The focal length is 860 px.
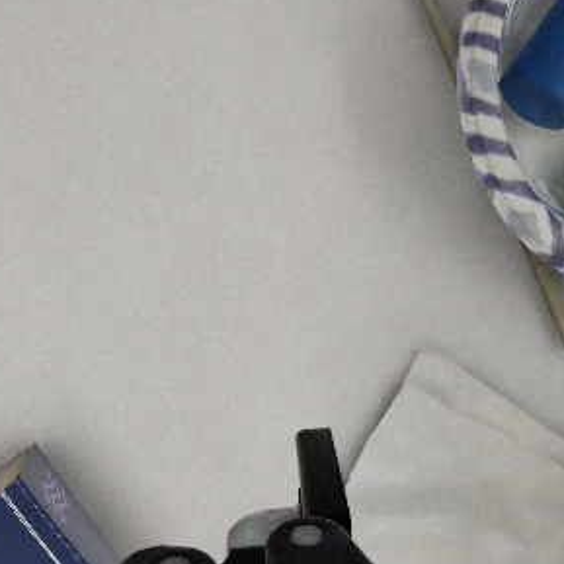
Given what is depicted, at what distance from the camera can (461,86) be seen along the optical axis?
288 millimetres

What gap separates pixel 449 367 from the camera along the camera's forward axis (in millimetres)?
322

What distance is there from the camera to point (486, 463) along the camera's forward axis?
0.32 metres

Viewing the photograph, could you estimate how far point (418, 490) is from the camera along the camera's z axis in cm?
31.4

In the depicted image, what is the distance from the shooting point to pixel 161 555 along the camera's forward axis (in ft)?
0.38

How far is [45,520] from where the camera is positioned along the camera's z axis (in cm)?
25.6

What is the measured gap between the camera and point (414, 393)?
0.32 metres

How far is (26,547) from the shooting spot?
25.4 cm

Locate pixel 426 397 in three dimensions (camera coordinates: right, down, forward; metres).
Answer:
(0.054, 0.043, 0.317)

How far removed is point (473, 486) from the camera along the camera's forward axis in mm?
319
